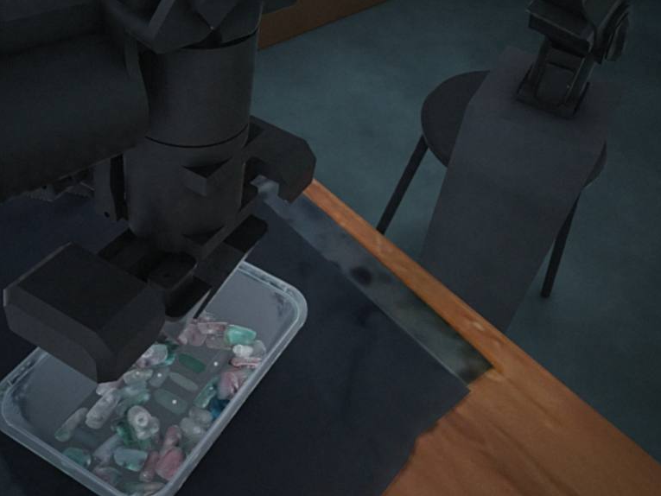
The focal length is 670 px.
Which is more close to camera, the spot at column 578, row 339 or the green press-on nail at column 190, row 362? -> The green press-on nail at column 190, row 362
Find the distance between the green press-on nail at column 190, row 362 and the spot at column 102, row 341. Report lengths in inches. No need to be exact. Write numbers in words. -> Seven inches
Does the gap between the lens and the spot at column 627, row 389 exceed 100 inches? -> No
Work out which of the spot at column 191, row 86 and the spot at column 4, row 473 is closer to the camera. -> The spot at column 191, row 86
What's the distance to the spot at column 345, row 429 from the camera position? Report lengths in inches. No need to be exact. Write numbers in words. -> Seventeen inches
Estimate the distance from the camera to the spot at column 22, row 357. Report lengths in inches. No need to be exact. Write numbers in words. -> Seventeen inches
